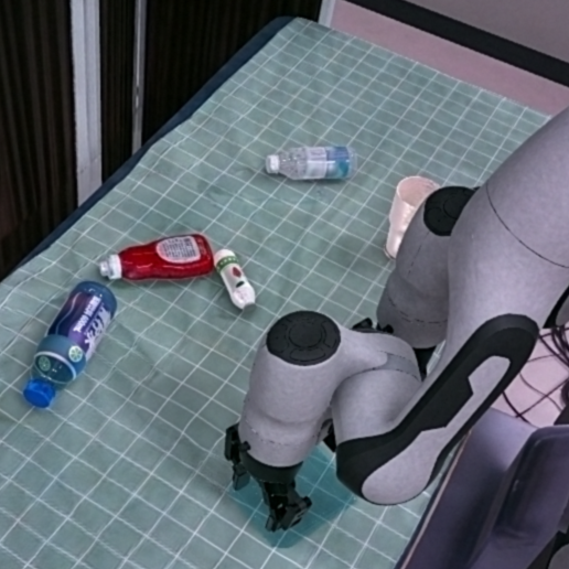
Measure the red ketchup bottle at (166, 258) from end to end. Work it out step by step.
Physical size ~ 14.3 cm
Edges: (121, 264), (212, 253)
Apparent size = sqrt((212 - 121)**2 + (264 - 253)**2) = 92 px
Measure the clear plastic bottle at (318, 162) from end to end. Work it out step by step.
Physical size ~ 13.6 cm
Edges: (280, 163), (357, 161)
Apparent size = sqrt((357 - 280)**2 + (163 - 161)**2) = 77 px
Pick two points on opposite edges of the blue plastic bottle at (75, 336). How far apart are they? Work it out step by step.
Physical size ~ 6.9 cm
Edges: (52, 323), (95, 347)
Apparent size = sqrt((95 - 52)**2 + (347 - 323)**2) = 49 px
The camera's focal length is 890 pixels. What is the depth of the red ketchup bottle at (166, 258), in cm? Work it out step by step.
Depth = focal length * physical size / apparent size = 890 * 14.3 / 92 = 138.3 cm
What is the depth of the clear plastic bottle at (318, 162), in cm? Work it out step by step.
Depth = focal length * physical size / apparent size = 890 * 13.6 / 77 = 157.2 cm
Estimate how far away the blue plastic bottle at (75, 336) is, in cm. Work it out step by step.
Depth = focal length * physical size / apparent size = 890 * 6.9 / 49 = 125.3 cm
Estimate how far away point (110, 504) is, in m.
1.143
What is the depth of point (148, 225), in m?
1.468
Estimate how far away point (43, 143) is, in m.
1.794
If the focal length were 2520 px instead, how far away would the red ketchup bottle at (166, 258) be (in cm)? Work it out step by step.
Depth = focal length * physical size / apparent size = 2520 * 14.3 / 92 = 391.7 cm
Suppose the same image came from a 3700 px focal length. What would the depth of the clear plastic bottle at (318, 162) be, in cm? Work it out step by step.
Depth = focal length * physical size / apparent size = 3700 * 13.6 / 77 = 653.5 cm
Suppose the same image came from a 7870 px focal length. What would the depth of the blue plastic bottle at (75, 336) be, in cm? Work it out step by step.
Depth = focal length * physical size / apparent size = 7870 * 6.9 / 49 = 1108.2 cm
